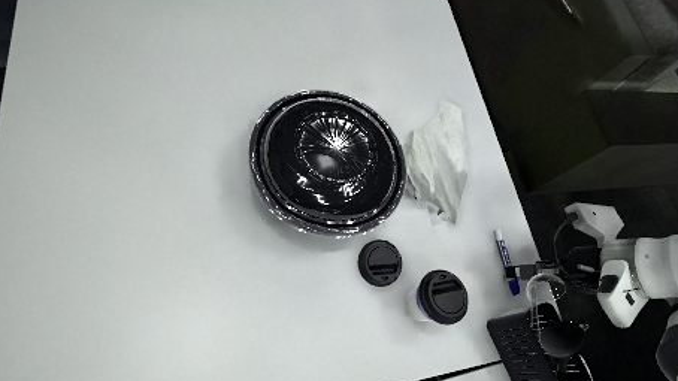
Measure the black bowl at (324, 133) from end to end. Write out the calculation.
Real size ≈ 26.6 cm
Endpoints: (246, 162), (406, 162)
Apparent size = 406 - 246 = 160 px
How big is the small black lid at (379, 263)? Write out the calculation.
Real size ≈ 7.9 cm
Endpoints: (379, 239), (379, 286)
Apparent size = 286 - 239 = 47 px
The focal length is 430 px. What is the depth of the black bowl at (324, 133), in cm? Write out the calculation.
Distance = focal length · real size / apparent size = 430 · 26.6 / 160 = 71.5 cm
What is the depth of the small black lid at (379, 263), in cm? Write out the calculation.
Distance = focal length · real size / apparent size = 430 · 7.9 / 47 = 72.3 cm
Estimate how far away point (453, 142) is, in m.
0.894
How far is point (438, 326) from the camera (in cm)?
72.6
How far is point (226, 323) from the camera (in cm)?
62.6
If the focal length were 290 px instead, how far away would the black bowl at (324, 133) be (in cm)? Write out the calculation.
Distance = focal length · real size / apparent size = 290 · 26.6 / 160 = 48.2 cm
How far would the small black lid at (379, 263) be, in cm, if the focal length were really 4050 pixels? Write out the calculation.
Distance = focal length · real size / apparent size = 4050 · 7.9 / 47 = 680.7 cm
